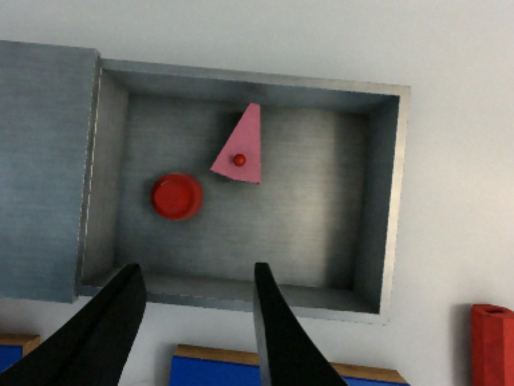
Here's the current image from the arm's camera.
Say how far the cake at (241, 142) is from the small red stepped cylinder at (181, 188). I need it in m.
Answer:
~0.046 metres
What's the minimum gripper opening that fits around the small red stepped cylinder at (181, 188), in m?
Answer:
~0.034 metres
